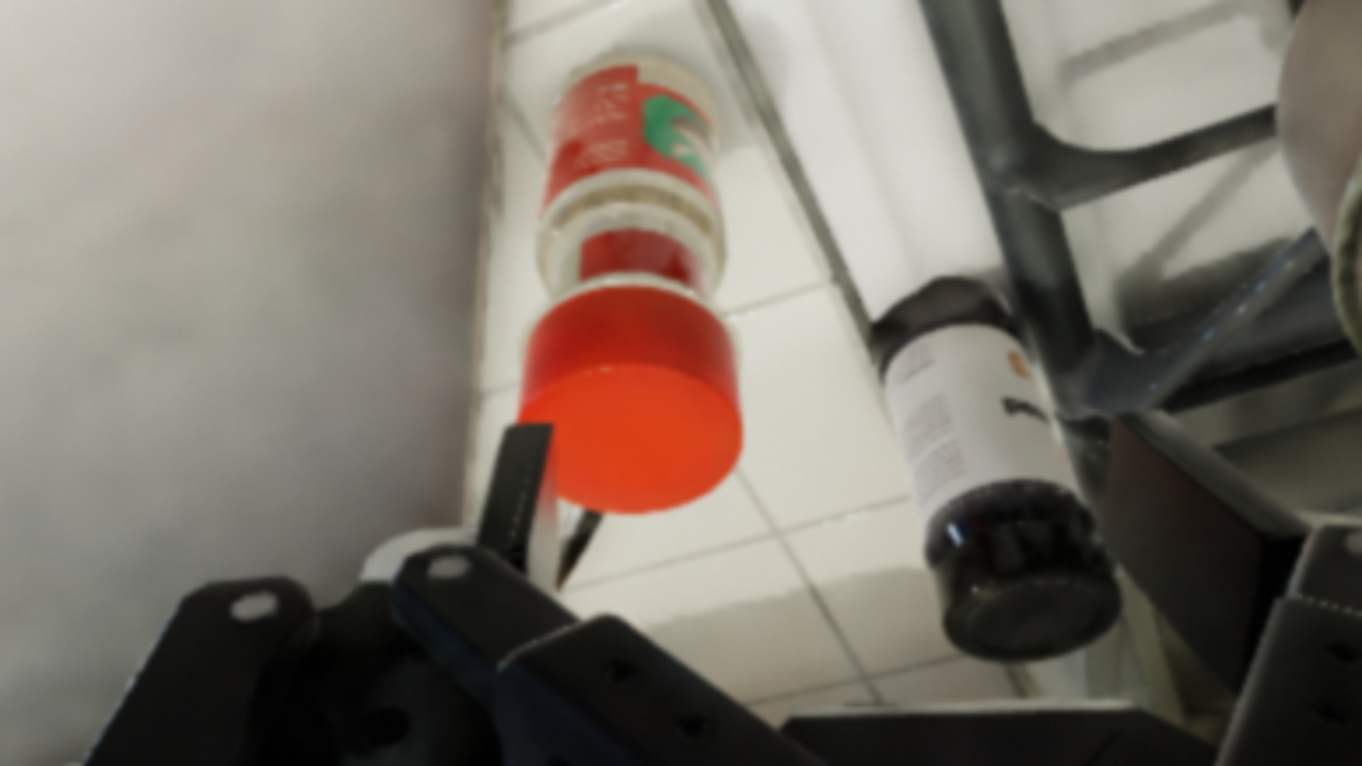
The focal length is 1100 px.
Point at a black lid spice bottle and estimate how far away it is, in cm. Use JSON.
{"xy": [992, 424], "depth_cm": 29.7}
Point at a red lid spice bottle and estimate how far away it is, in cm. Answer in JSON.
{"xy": [645, 159], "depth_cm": 24.7}
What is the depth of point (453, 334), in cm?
32.5
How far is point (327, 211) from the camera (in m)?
0.285
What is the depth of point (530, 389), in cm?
20.6
